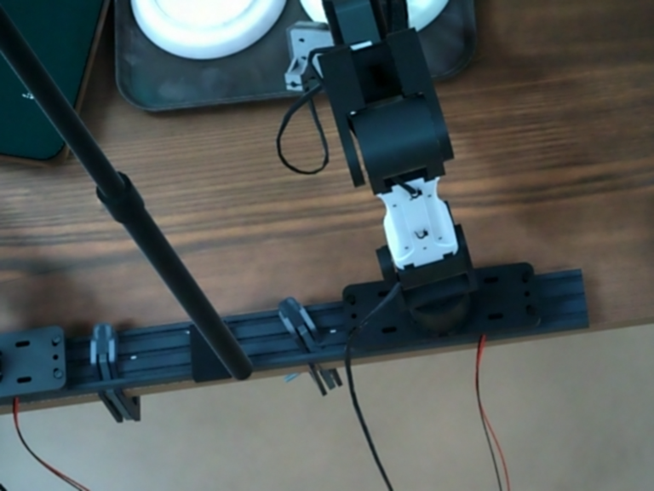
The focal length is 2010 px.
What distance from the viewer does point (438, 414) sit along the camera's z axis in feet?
9.443

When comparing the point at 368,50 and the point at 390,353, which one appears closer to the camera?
the point at 368,50

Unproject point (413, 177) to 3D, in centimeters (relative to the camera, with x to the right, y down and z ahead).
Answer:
(7.6, -6.0, 176.8)

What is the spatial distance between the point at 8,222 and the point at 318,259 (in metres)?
0.354

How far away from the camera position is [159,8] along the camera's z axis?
2.269 metres

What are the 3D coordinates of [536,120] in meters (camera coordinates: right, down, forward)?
(0.227, -0.135, 2.184)

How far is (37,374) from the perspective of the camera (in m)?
2.112

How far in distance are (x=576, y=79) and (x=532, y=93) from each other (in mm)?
50

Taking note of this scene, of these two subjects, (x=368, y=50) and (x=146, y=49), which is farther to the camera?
(x=146, y=49)

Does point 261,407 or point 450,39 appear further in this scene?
point 261,407

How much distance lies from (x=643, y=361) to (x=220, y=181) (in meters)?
0.893

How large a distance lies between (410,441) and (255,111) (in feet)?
2.589

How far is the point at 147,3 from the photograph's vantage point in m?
2.278

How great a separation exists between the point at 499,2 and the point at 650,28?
16.9 cm

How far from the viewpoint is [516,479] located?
111.34 inches

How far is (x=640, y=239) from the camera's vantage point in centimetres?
211.9

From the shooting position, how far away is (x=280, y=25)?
7.442 ft

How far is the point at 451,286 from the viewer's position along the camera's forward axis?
6.574ft

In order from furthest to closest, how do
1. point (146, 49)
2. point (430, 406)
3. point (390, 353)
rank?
point (430, 406) → point (146, 49) → point (390, 353)

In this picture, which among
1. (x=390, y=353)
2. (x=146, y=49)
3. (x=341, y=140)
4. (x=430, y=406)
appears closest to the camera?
(x=341, y=140)

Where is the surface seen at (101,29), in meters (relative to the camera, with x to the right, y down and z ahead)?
(-0.257, -0.246, 2.295)

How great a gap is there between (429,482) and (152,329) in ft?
2.673

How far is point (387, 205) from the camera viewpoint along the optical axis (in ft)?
5.949
